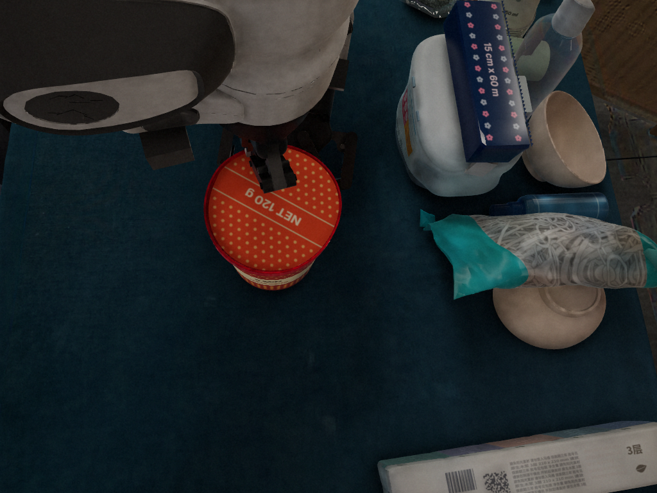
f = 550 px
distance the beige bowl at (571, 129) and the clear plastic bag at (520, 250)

9.5 in

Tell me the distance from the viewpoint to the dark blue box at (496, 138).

19.6 in

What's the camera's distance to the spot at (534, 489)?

19.1 in

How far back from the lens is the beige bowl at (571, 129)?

26.2 in

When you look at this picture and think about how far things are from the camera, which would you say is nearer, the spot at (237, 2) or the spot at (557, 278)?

The spot at (237, 2)

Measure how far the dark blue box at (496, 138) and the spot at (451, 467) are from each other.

11.6 in

